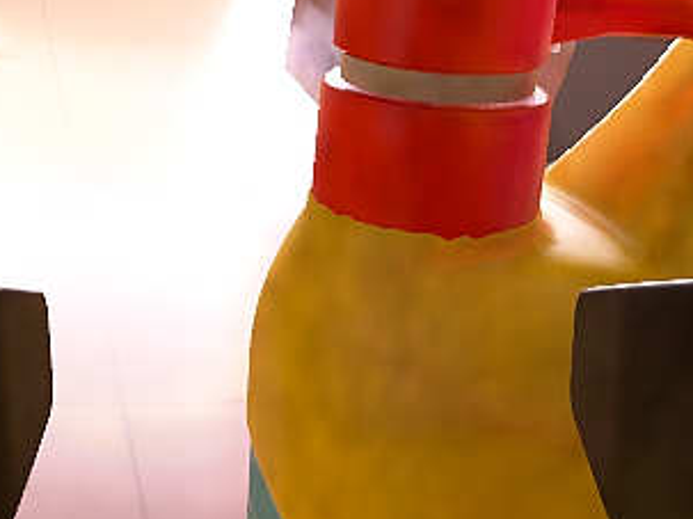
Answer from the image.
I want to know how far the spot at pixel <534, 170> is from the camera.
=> 15.9 cm
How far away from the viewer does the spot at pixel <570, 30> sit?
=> 16.1 cm
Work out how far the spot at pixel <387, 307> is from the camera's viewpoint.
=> 15.3 cm
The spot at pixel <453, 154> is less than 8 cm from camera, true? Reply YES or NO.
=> NO
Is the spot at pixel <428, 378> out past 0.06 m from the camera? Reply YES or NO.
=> YES
